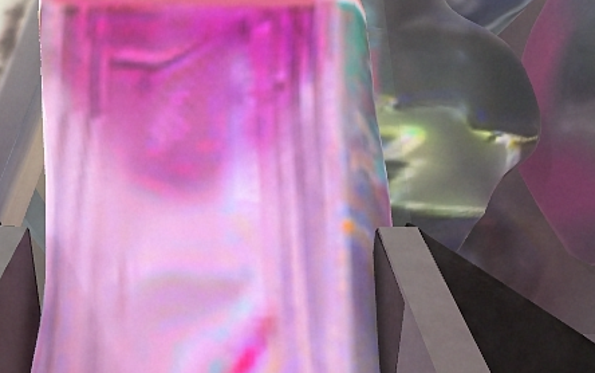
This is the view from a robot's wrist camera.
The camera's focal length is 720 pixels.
- From where this photo was taken, how far away is the spot at 473,299? (in cm) Reply in plain English.
- I'd say 10 cm.
- how far away is the spot at 343,345 from the camera in this shot
(in cm) Reply in plain English.
- Its depth is about 11 cm.
- How far does the spot at 229,63 lie from the point of view of this shot? (in cm) Reply in plain English.
- 13 cm from the camera.
- Quick check: how far is the spot at 102,65 from the spot at 229,63? (in cm) Reply in plain English.
- approx 2 cm
